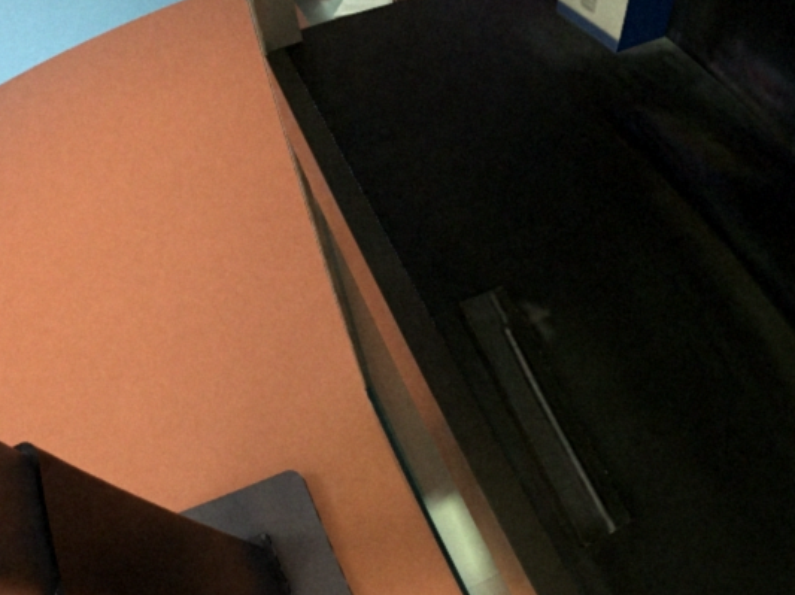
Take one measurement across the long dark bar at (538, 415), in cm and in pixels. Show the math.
Physical span ≈ 2.9 cm
Edges: (514, 428), (568, 400)
Apparent span = √((568 − 514)² + (428 − 400)²) = 61 px
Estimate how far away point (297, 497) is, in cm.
112.1
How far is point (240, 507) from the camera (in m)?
1.110
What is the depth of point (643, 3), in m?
0.385
